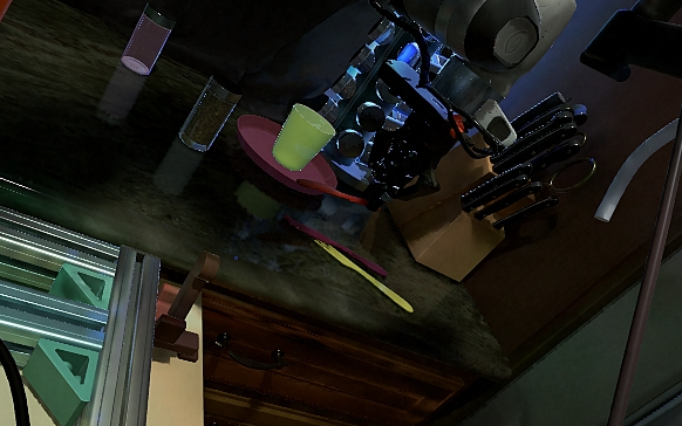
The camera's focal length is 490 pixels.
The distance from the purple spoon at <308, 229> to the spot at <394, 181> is 0.144 m.
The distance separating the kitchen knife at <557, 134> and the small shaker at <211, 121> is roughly 0.454 m.
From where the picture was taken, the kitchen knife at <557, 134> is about 0.676 m away.
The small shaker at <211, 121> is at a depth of 0.609 m.
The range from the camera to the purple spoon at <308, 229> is 0.633 m.
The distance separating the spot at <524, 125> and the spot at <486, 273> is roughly 0.253 m.
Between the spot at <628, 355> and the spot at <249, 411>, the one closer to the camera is the spot at <628, 355>.
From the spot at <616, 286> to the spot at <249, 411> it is 0.514 m.
